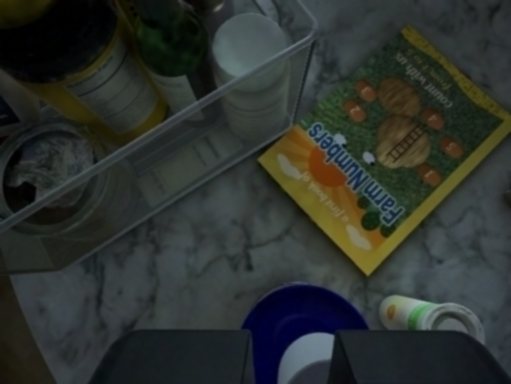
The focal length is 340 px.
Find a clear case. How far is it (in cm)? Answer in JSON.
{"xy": [127, 200], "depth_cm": 23.5}
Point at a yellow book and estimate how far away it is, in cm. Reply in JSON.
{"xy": [382, 187], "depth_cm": 28.4}
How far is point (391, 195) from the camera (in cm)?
28.3
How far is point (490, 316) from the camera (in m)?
0.269
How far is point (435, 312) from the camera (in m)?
0.191
